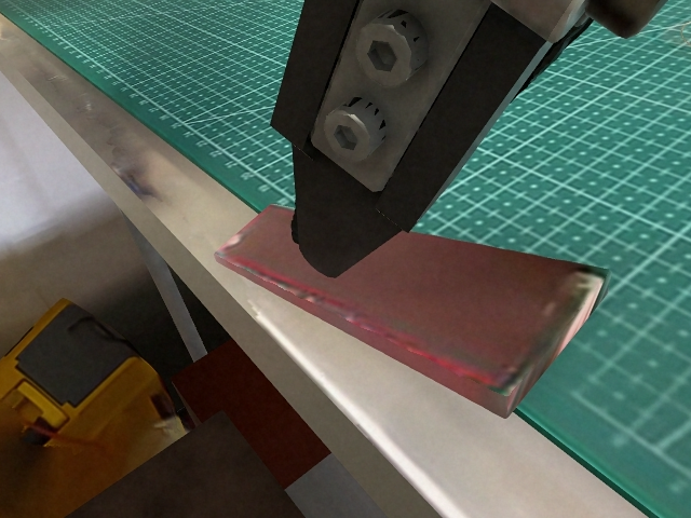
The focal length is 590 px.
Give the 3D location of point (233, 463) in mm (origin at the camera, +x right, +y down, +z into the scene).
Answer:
(-91, 167, 481)

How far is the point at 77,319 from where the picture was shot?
2.552 ft

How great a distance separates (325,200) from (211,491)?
443 millimetres

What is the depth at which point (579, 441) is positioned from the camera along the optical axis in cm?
9.7

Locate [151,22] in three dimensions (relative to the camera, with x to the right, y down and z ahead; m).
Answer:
(-0.100, -0.122, 0.303)

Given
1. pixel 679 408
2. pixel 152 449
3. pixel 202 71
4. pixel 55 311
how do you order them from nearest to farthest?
1. pixel 679 408
2. pixel 202 71
3. pixel 55 311
4. pixel 152 449

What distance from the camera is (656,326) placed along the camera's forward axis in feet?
0.37

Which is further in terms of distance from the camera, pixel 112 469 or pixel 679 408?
pixel 112 469

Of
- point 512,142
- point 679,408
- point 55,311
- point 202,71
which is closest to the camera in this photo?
point 679,408

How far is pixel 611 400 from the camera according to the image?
0.333ft

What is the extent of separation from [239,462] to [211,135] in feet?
1.16

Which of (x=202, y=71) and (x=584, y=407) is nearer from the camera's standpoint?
(x=584, y=407)

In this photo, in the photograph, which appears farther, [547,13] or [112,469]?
[112,469]

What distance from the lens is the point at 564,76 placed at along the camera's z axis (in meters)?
0.19

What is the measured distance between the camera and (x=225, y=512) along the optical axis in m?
0.45

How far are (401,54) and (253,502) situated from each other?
0.46 metres

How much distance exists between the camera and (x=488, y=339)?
0.351 ft

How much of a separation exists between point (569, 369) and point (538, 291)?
0.02 metres

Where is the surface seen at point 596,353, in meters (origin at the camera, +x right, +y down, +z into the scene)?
(0.047, 0.018, 0.109)

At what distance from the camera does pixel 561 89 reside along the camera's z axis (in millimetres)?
187

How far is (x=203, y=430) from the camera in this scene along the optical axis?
1.674 ft

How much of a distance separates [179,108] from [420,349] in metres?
0.15
